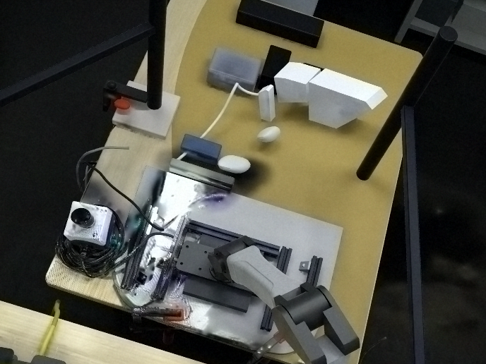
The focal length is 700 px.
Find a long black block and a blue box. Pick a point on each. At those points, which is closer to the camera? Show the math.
Long black block: at (311, 27), depth ~ 178.1 cm
Blue box: at (211, 156), depth ~ 157.9 cm
Comparison: 157.9 < 178.1
Closer to the camera: blue box
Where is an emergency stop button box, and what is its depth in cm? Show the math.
Position in the image: (95, 224)
Edges: (83, 256), (93, 205)
Apparent span = sqrt((93 - 83)**2 + (256 - 205)**2) = 52 px
Actual span ~ 10.6 cm
Distance = focal length * actual span / apparent span = 700 * 10.6 / 52 = 142.7 cm
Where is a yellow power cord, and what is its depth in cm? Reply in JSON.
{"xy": [56, 310], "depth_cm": 142.2}
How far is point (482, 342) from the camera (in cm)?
247.2
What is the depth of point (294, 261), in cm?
154.1
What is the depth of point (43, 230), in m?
2.372
